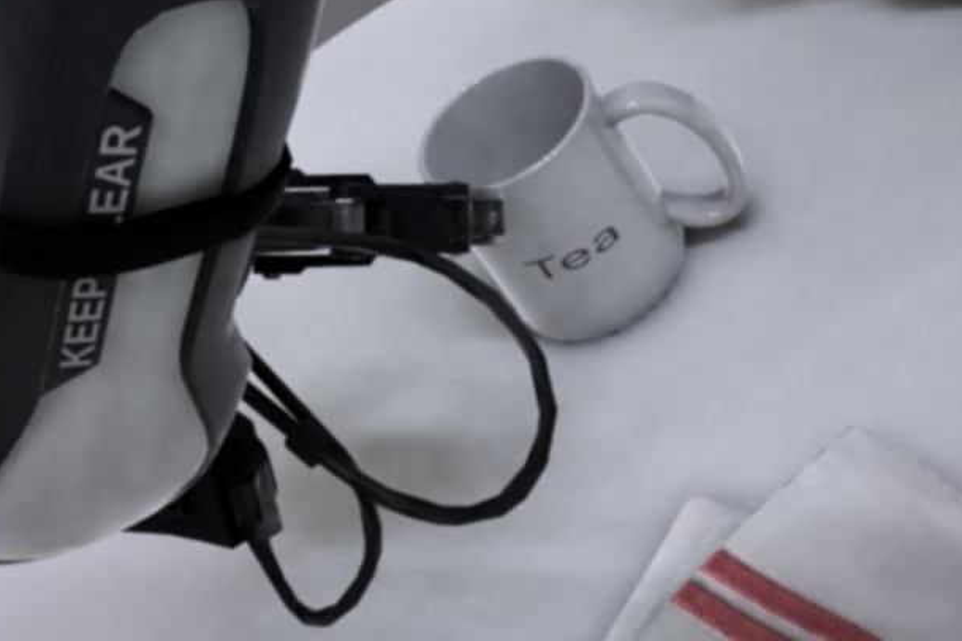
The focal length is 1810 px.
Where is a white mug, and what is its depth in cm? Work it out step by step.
Position in the image: (511, 116)
Endpoints: (508, 61), (668, 284)
Size in pixels = sqrt((668 - 508)**2 + (284 - 61)**2) = 274 px
Actual size ~ 11.7 cm
Depth = focal length * actual size / size in pixels = 1810 * 11.7 / 274 = 77.3 cm
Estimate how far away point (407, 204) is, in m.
0.621
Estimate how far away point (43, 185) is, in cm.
32.8
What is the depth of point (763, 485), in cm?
67.5
